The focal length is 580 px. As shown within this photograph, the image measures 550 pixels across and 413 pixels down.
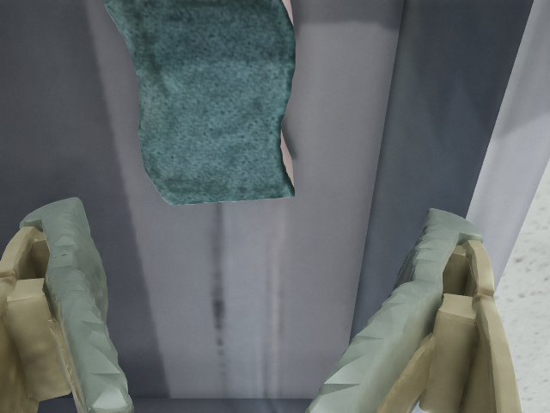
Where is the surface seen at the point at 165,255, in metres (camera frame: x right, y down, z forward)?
(-0.067, 0.030, 0.359)

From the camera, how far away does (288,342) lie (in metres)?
0.424

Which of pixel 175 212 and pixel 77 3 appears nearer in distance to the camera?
pixel 77 3

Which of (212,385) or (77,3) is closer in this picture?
(77,3)

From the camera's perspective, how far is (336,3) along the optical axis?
9.98 inches

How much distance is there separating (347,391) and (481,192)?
0.327 feet

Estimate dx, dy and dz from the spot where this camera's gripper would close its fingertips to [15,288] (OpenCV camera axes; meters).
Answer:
(-0.049, 0.011, -0.050)

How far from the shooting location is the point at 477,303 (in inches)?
4.64

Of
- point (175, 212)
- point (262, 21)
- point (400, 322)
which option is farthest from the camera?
point (175, 212)

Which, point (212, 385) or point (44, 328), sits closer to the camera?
point (44, 328)

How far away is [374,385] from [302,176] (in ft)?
0.744

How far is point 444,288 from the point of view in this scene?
0.479 feet

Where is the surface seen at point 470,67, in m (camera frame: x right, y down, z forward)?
(0.058, -0.041, 0.174)

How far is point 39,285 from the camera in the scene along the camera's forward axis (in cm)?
12.4

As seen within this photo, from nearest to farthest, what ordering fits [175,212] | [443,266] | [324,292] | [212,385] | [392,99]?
[443,266] → [392,99] → [175,212] → [324,292] → [212,385]

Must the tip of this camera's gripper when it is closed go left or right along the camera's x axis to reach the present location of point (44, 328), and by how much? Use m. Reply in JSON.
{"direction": "left", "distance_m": 0.044}

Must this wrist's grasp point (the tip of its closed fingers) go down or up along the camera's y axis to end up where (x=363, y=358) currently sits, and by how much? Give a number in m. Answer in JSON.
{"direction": "down", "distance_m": 0.018}

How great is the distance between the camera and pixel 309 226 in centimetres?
34.5

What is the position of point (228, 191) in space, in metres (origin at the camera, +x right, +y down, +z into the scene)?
(-0.023, -0.007, 0.285)

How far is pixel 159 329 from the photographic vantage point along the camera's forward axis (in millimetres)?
410

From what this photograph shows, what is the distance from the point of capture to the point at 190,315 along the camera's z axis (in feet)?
1.312

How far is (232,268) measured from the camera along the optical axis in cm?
36.8

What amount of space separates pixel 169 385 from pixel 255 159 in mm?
259

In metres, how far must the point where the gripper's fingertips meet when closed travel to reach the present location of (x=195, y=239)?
0.182

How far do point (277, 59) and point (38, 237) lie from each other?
129 mm

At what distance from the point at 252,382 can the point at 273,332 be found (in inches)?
2.68

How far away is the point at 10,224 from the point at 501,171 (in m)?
0.278
